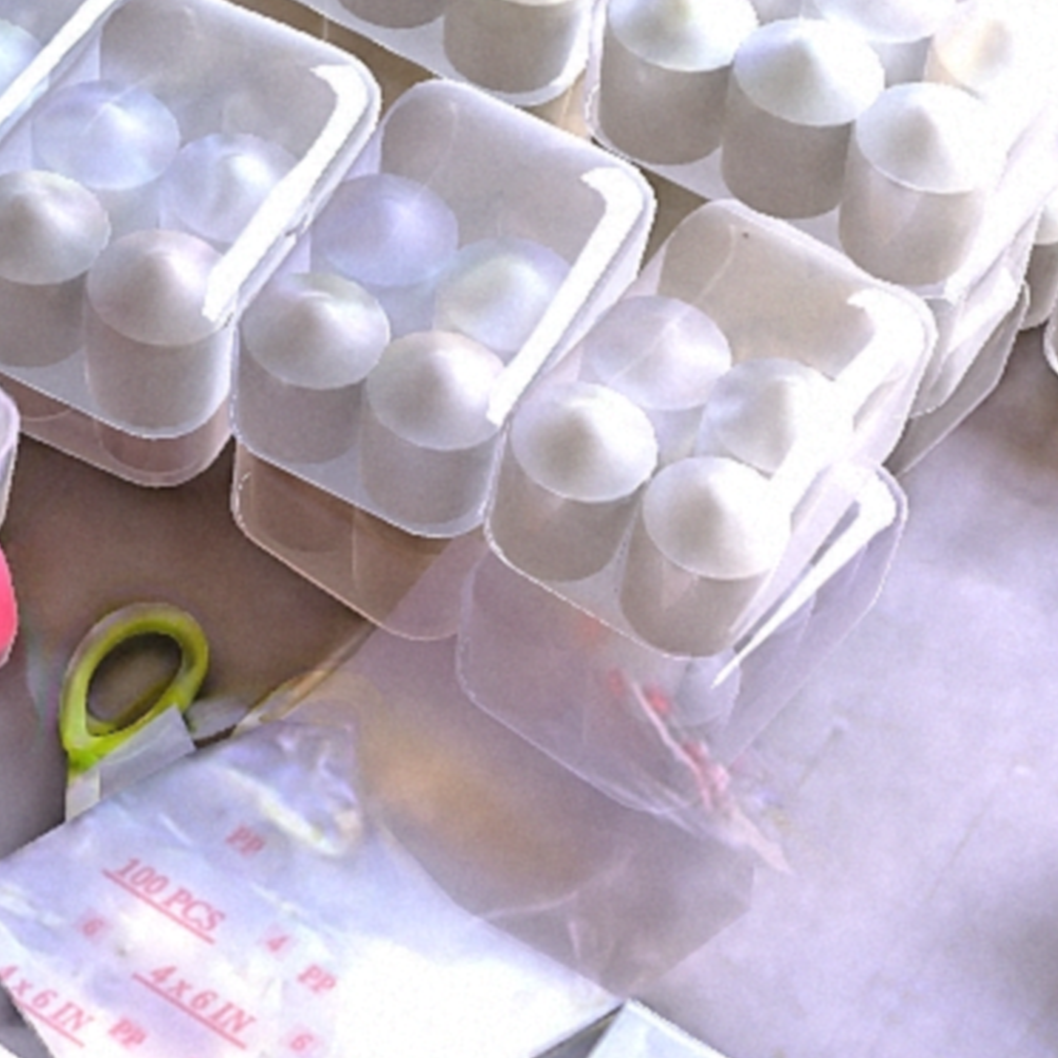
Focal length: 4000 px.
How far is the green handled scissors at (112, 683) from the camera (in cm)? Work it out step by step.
Physical size ≈ 4.4 cm
Edge pixels: (59, 718), (199, 628)
Size in pixels = sqrt((199 - 59)^2 + (718 - 628)^2) = 166 px
Distance = focal length * physical size / size in pixels = 4000 * 4.4 / 166 = 106.0 cm
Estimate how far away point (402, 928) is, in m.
0.980
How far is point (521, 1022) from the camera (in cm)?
97.8
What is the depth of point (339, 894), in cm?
98.2
